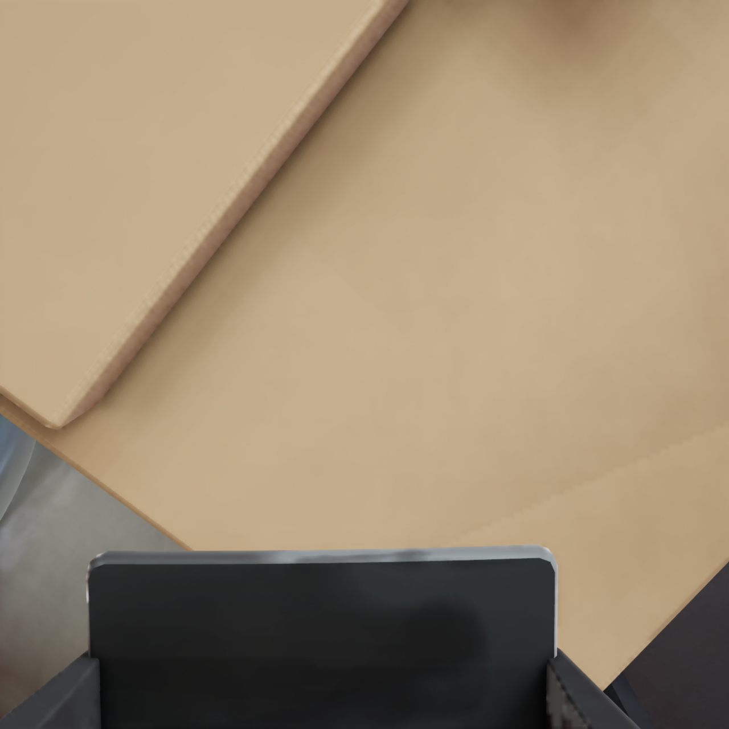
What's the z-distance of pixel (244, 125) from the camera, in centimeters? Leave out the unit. 17.4
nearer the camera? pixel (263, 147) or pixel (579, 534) pixel (263, 147)
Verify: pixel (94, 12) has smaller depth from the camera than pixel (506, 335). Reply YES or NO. YES.
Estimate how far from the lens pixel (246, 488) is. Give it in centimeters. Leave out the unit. 22.1
